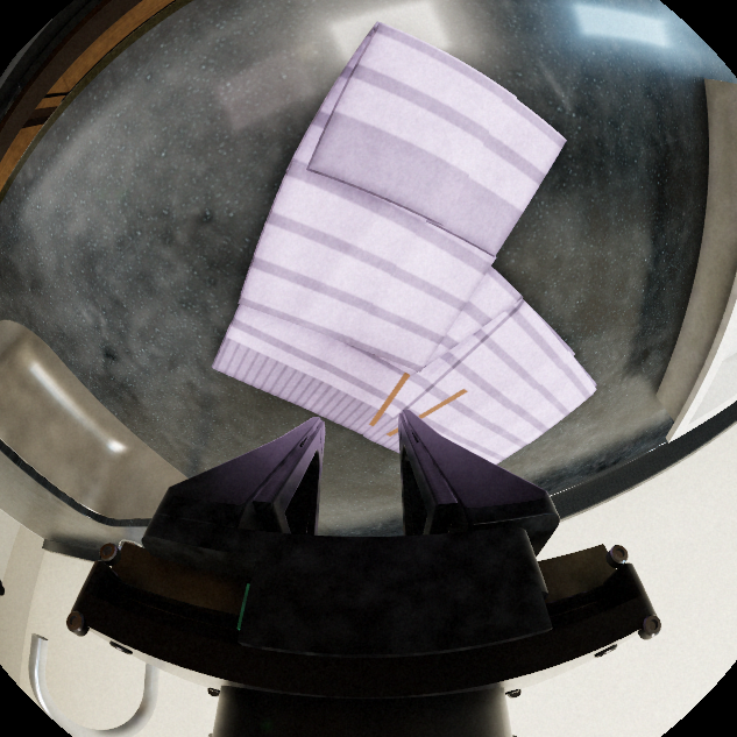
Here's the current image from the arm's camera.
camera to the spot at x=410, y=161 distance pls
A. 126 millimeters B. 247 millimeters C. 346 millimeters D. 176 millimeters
A
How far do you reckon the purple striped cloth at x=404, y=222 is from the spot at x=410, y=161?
31 millimeters
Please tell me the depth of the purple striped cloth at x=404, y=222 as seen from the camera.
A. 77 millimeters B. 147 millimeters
B
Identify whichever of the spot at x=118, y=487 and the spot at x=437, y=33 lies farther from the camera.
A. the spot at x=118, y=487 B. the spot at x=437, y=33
A
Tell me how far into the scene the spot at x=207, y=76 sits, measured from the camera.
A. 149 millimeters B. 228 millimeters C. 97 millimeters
C
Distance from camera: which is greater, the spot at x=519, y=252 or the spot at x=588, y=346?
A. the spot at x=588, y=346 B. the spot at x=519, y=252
A
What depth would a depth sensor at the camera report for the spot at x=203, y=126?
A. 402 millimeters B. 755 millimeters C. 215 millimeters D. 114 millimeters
D
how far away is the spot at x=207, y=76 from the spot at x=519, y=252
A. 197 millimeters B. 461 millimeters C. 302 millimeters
A
